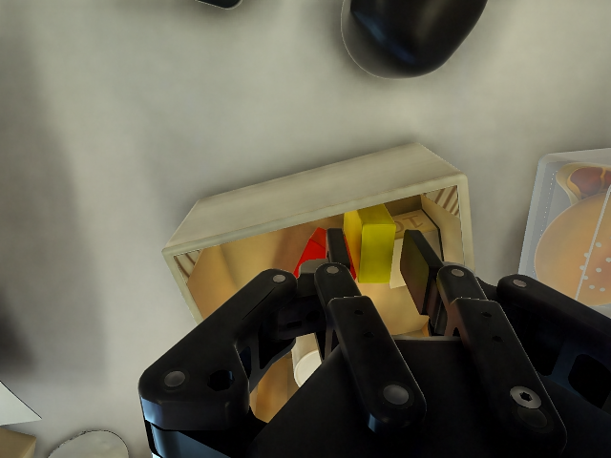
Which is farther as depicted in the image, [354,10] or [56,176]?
[56,176]

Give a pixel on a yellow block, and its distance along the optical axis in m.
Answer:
(371, 224), 0.153 m

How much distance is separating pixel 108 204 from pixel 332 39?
155mm

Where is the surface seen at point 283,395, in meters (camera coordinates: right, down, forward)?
(-0.014, 0.104, 0.228)

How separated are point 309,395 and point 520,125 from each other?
0.626 feet

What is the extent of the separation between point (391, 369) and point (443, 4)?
128mm

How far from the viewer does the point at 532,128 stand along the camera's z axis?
0.20 metres

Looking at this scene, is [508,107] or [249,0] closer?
[249,0]

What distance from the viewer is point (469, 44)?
0.18 metres

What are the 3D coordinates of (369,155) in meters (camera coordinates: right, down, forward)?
(0.035, -0.041, 0.201)

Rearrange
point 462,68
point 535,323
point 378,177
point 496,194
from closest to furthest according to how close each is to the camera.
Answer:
point 535,323 → point 378,177 → point 462,68 → point 496,194

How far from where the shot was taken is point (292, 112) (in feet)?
0.64

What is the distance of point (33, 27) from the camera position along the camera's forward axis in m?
0.18

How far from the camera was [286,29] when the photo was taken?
178 millimetres

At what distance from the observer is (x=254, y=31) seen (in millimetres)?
178

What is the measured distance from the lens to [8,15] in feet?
0.57

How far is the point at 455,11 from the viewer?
0.443 ft

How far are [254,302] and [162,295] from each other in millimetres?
156
